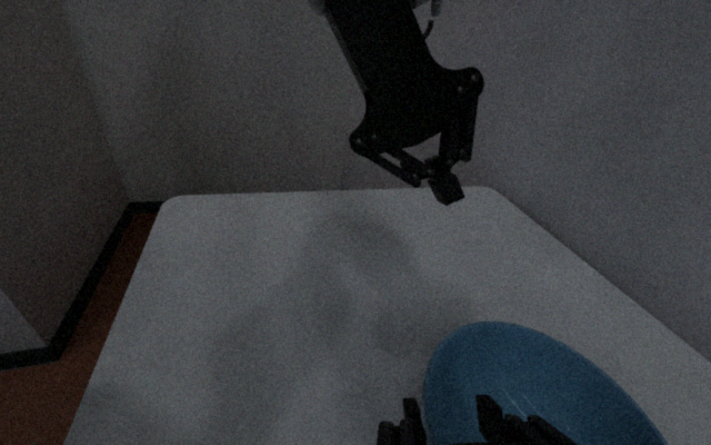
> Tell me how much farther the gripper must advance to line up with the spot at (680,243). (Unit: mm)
178 mm
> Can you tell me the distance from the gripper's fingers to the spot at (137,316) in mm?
289 mm
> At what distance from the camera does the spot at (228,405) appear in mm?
237 mm
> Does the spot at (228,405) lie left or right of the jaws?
left
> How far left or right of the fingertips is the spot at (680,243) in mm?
right 319 mm
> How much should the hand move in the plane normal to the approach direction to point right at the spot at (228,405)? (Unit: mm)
left 156 mm, then down 24 mm
